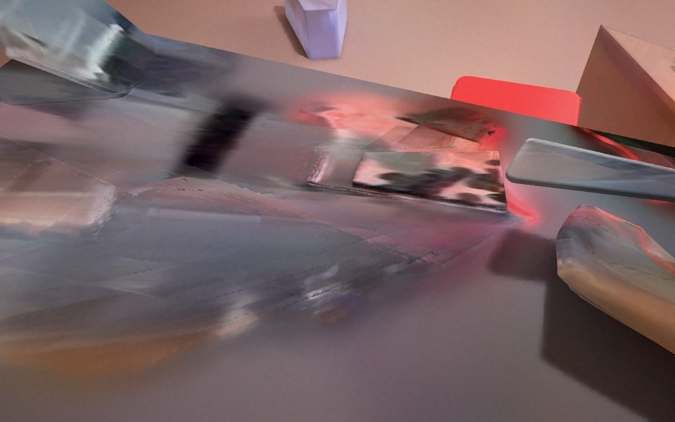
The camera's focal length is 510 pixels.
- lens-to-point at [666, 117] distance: 4.3 feet
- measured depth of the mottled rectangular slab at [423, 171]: 3.1 feet
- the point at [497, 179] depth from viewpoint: 3.0 feet
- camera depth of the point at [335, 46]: 7.1 feet
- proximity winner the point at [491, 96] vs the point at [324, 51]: the point at [491, 96]
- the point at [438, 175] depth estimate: 3.1 feet
